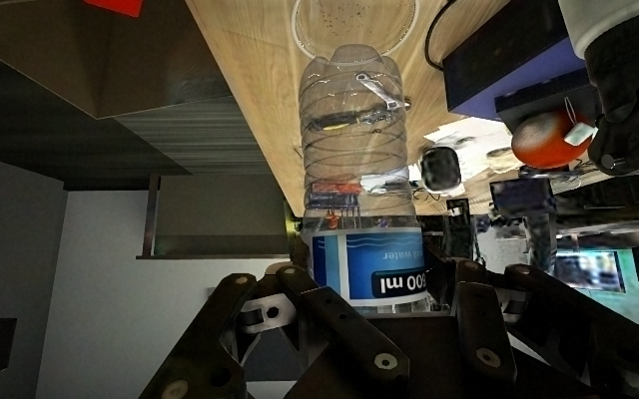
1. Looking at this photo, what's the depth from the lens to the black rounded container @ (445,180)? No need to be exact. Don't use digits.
Seventy-two centimetres.
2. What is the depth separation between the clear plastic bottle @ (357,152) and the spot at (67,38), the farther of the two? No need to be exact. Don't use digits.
Seventy centimetres.
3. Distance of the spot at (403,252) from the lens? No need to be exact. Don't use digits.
Fourteen centimetres.
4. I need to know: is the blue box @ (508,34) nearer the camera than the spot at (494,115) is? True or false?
True.
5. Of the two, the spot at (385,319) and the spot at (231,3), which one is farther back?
The spot at (231,3).
